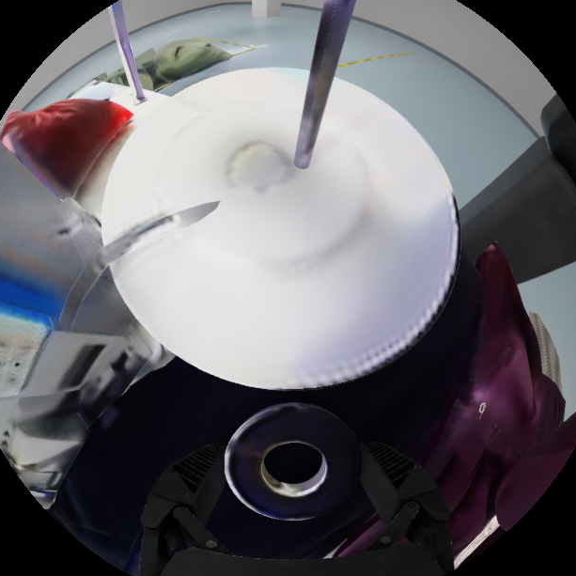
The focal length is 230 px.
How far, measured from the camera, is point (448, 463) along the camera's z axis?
13.4 centimetres

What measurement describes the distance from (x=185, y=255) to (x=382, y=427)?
0.590 feet

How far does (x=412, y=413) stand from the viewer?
0.15 metres

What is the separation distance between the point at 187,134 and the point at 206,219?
53 mm

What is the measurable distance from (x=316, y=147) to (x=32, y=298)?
16.1 cm

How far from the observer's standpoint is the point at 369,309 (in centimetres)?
8.7

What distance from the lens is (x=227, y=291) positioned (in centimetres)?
8.0

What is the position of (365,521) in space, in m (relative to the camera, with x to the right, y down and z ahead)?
(0.078, 0.235, 0.132)

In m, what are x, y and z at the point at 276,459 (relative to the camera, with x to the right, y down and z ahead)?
(-0.008, 0.123, 0.131)

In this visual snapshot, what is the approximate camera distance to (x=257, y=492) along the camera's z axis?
0.10m

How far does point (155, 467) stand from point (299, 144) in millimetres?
240

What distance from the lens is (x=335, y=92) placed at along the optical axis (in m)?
0.11

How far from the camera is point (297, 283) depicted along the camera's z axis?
8.4 cm

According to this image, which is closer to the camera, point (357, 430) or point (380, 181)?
point (380, 181)

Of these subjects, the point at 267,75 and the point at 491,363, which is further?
the point at 491,363

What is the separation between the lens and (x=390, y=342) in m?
0.09
